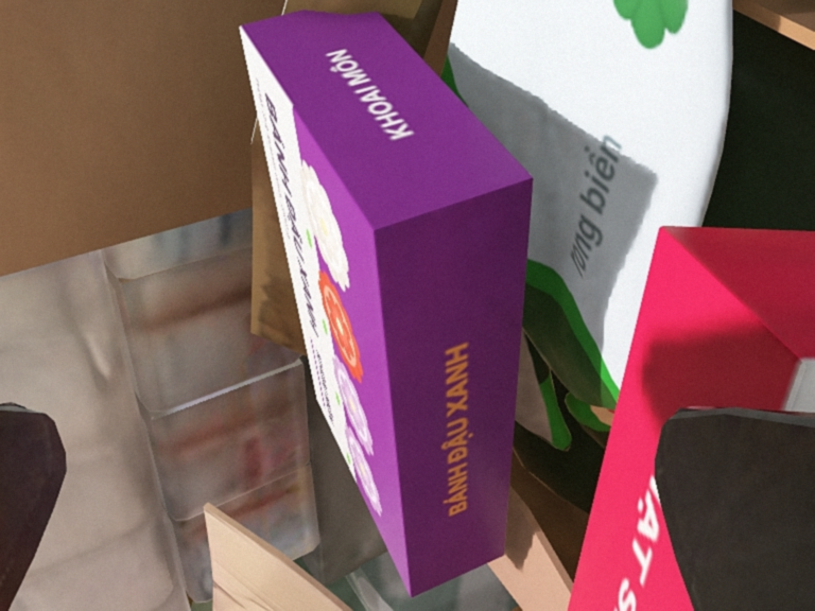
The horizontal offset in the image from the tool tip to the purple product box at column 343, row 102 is 14 mm to the left.
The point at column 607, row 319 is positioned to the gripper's right.
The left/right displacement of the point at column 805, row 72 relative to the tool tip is 146 mm to the right.
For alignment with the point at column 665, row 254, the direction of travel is right.
